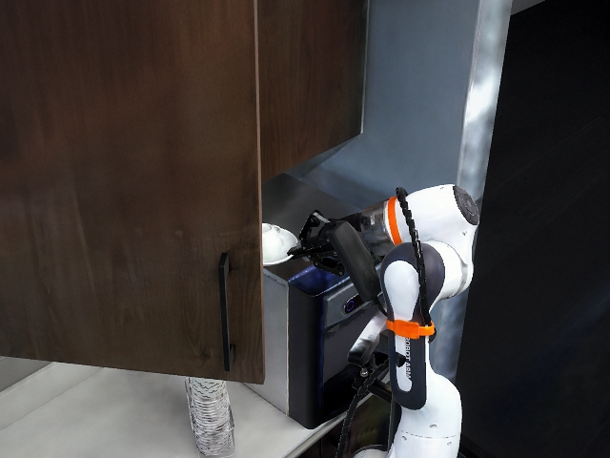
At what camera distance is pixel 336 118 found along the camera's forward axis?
204.4 centimetres

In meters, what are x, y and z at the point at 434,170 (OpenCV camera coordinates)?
(0.339, -0.154, 2.051)

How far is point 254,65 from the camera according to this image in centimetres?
102.9

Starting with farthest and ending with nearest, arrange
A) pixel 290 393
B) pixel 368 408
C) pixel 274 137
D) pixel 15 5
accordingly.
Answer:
pixel 368 408
pixel 290 393
pixel 274 137
pixel 15 5

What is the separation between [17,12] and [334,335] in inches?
50.35

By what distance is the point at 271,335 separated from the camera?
78.28 inches

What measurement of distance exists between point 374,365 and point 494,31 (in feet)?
2.824

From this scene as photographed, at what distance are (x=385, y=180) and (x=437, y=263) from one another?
41.68 inches

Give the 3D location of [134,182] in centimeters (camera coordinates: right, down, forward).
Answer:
(-25.1, -6.8, 115.6)

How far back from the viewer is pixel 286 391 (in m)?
2.045

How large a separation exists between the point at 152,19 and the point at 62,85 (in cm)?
17.2

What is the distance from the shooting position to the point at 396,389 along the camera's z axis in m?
1.209

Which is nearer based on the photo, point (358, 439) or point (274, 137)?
point (274, 137)

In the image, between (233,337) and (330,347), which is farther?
(330,347)

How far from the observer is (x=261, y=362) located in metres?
1.318

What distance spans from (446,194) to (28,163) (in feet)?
2.079

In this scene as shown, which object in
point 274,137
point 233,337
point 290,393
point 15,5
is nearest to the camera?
point 15,5

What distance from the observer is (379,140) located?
7.026 ft

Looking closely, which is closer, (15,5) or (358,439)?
(15,5)

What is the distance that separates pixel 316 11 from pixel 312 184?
691 millimetres

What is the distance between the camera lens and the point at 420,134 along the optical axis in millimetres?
2032

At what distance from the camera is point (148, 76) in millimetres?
1059

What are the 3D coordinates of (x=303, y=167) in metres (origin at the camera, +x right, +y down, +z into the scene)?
(-0.004, -0.189, 2.406)
